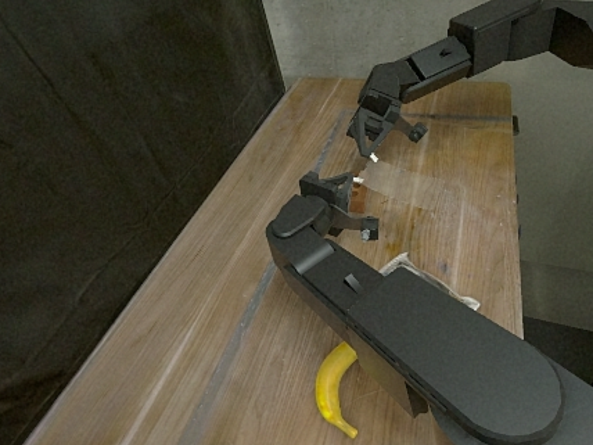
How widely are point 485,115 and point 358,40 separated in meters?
0.49

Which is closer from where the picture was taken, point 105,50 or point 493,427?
point 493,427

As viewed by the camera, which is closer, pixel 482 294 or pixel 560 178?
pixel 482 294

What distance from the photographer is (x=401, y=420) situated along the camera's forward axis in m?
0.53

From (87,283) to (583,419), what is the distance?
2.490 ft

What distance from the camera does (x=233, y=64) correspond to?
101.6cm

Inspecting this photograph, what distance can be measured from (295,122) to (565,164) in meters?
0.97

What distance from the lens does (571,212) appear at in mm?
1364

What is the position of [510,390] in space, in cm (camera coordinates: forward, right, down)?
(24.4, 14.7, 11.5)

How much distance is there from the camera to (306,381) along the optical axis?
0.58 m

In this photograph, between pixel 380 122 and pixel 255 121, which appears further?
pixel 255 121

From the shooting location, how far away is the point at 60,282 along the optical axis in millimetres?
644

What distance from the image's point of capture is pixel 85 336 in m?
0.70

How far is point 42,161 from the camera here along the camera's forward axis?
1.826ft

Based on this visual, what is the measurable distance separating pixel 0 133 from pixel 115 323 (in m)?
0.40

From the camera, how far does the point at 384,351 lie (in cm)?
29.6

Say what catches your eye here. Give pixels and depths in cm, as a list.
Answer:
- yellow banana (326, 408): 52.5 cm

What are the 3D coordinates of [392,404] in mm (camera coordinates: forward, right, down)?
(541, 147, 275)
